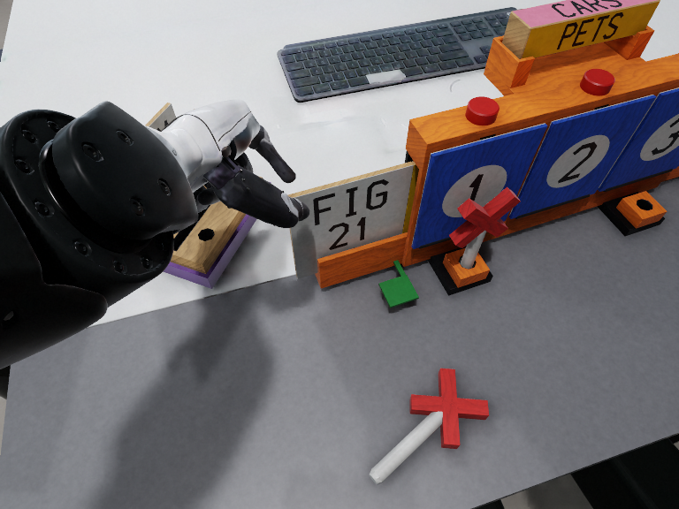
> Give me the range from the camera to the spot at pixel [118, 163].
14.8 cm
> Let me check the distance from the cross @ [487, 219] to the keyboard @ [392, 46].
42.6 cm
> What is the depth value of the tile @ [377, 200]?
39.8 cm
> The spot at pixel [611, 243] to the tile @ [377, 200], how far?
28.5 cm
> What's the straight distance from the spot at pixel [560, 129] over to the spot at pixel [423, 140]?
12.2 cm
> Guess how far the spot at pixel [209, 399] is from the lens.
40.6 cm
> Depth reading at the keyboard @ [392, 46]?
70.8 cm
